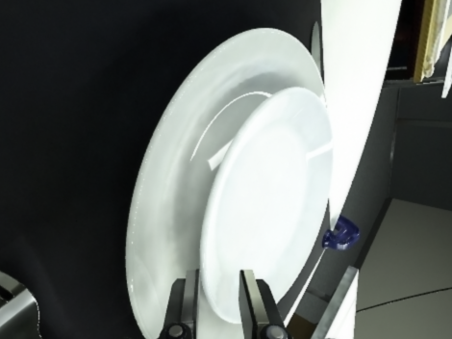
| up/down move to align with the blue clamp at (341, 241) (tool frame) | 4.4 inches down |
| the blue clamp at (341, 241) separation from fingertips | 13.3 inches |
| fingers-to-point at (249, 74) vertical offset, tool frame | 4.4 inches up |
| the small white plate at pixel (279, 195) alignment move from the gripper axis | 2.3 inches right / 0.6 inches up |
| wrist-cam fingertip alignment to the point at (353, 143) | 9.3 inches right / 1.3 inches up |
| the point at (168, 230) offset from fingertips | 1.1 inches left / 0.9 inches up / 0.7 inches forward |
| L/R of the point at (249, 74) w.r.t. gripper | Right |
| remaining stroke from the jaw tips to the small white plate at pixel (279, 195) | 4.0 inches |
